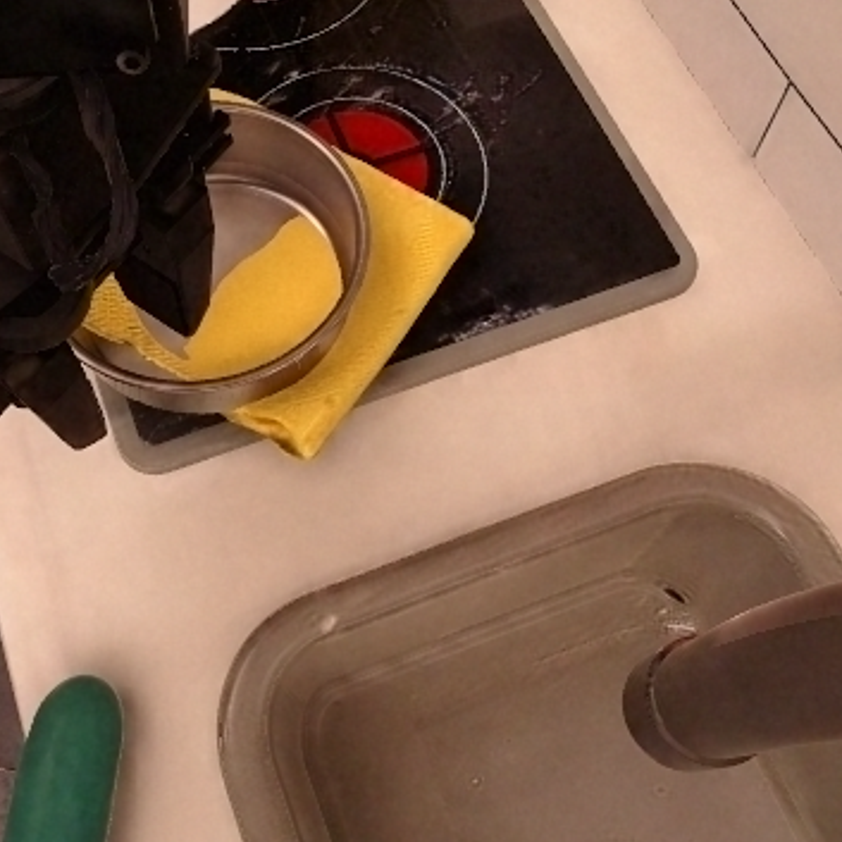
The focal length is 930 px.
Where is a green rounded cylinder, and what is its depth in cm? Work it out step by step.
Pixel: (58, 757)
Edges: (11, 791), (112, 807)
Apparent span = √((112 − 11)² + (807 − 791)²) = 102 px
Actual span ≈ 2.4 cm
Depth = focal length × actual span / apparent span = 930 × 2.4 / 102 = 21.9 cm
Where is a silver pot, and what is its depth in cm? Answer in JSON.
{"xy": [285, 156], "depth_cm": 29.0}
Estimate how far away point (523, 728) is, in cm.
30.7
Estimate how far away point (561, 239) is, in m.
0.303
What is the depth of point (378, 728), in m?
0.308
